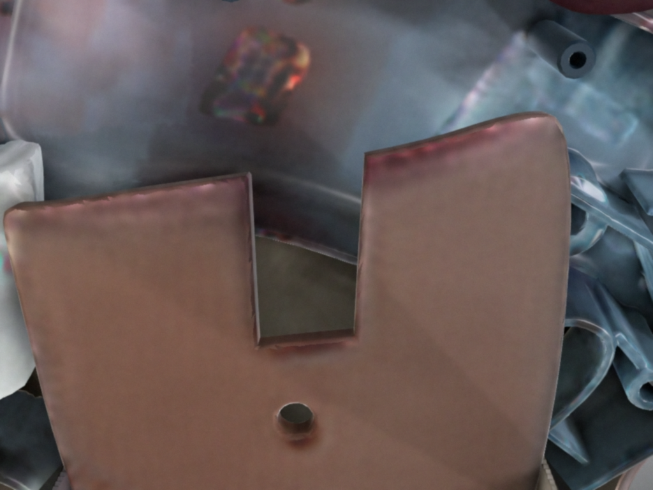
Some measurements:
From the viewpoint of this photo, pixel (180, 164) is 15.3 centimeters away.
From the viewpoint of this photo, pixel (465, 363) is 10.6 centimeters away.
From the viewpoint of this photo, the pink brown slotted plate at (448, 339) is 10.5 centimeters away.
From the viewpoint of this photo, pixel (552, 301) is 10.3 centimeters away.
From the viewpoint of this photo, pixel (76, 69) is 14.5 centimeters away.
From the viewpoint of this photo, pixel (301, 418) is 18.3 centimeters away.
